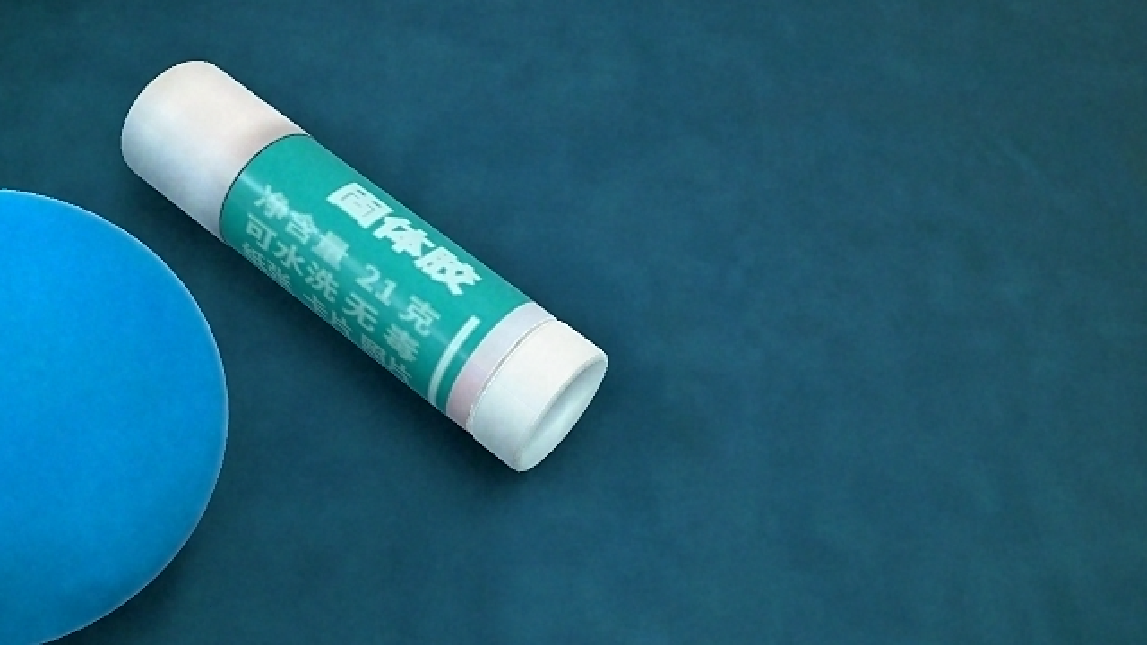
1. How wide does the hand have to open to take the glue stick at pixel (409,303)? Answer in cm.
2.4 cm.
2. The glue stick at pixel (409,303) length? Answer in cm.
7.1 cm.
